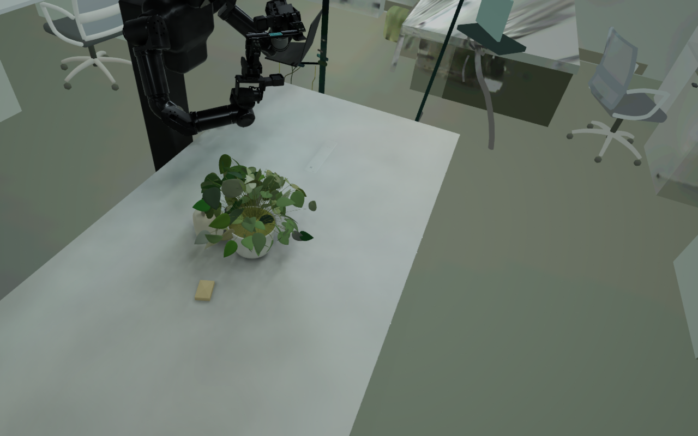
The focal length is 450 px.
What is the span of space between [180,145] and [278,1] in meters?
0.842

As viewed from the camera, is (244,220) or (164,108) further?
(164,108)

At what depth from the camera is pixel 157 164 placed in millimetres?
2249

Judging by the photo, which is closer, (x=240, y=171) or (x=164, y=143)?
(x=240, y=171)

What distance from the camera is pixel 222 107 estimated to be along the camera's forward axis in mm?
1724

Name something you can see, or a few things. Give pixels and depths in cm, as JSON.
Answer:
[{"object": "laptop", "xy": [300, 49], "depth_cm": 277.7}, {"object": "green plant", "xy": [239, 218], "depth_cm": 161.8}]

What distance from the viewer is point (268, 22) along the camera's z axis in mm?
1687

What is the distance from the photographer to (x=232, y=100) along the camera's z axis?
1.750 m

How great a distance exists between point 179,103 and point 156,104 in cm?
45.2

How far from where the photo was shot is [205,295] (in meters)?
1.525

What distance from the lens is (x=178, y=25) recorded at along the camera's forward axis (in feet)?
5.467

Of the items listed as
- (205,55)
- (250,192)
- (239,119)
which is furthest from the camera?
(205,55)

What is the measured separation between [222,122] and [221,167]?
0.172 meters

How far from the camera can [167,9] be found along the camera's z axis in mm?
1628

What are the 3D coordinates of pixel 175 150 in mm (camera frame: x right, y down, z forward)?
(-830, -326, 2157)

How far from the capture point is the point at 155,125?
2079 millimetres

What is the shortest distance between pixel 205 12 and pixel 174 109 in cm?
45.6

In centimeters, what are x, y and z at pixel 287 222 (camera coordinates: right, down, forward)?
(-21.2, 1.6, 155.2)
